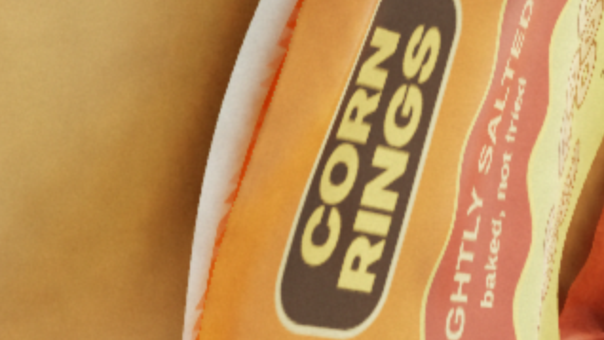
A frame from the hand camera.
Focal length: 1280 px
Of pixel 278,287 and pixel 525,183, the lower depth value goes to pixel 278,287.
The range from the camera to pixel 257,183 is 7.3 in.
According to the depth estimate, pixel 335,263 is 8.0 in from the camera.
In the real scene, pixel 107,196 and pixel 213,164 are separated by 0.7 in, point to point.
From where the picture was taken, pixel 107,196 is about 7.3 in away.
